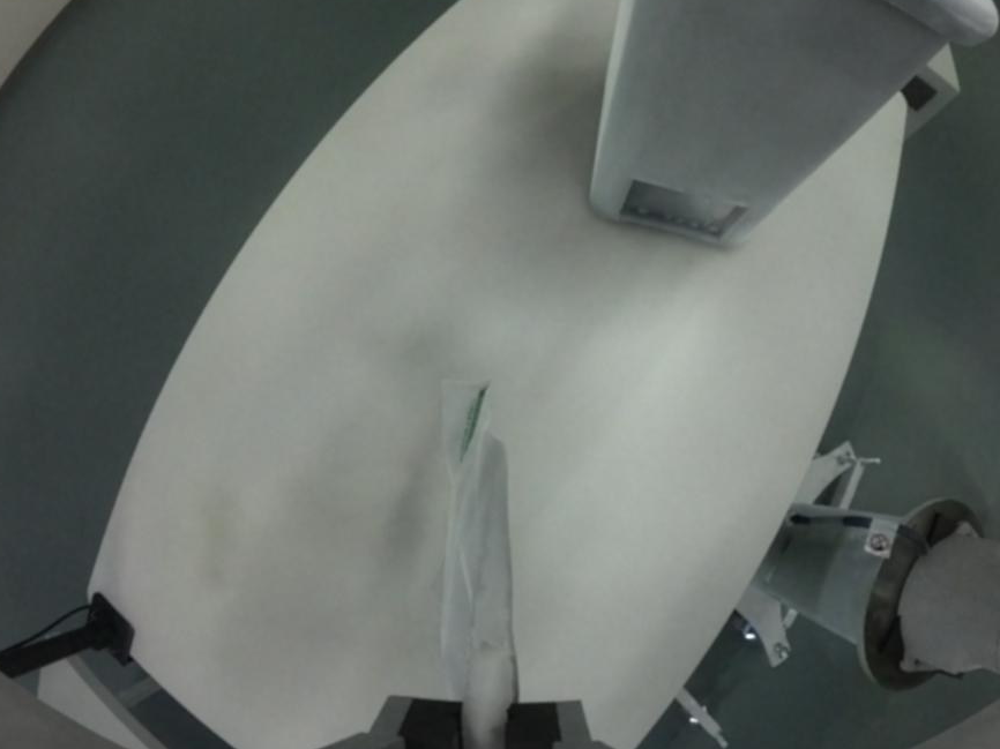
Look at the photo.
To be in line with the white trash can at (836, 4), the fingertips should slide 5.9 inches to the right.
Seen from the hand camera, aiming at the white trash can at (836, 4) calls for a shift up.
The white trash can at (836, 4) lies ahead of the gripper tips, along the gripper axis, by 0.9 inches.
